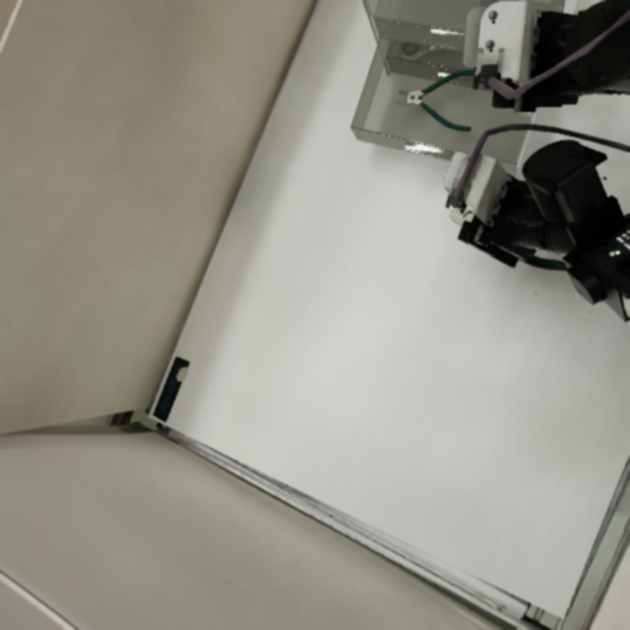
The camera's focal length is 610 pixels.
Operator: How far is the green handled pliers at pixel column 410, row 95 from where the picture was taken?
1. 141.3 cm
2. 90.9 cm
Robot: 2
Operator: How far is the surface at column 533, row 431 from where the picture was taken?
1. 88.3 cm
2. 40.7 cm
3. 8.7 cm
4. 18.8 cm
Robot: 1
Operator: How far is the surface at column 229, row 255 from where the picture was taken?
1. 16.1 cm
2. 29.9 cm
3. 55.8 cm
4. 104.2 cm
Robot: 4
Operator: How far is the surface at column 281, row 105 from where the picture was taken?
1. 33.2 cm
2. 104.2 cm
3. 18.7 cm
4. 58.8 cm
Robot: 2
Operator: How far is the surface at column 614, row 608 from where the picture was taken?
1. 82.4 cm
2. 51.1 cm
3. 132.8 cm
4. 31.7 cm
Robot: 1
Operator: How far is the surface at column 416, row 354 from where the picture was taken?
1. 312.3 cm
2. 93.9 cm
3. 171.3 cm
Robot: 2
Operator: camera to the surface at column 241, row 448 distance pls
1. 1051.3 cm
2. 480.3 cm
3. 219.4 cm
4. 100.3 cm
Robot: 4
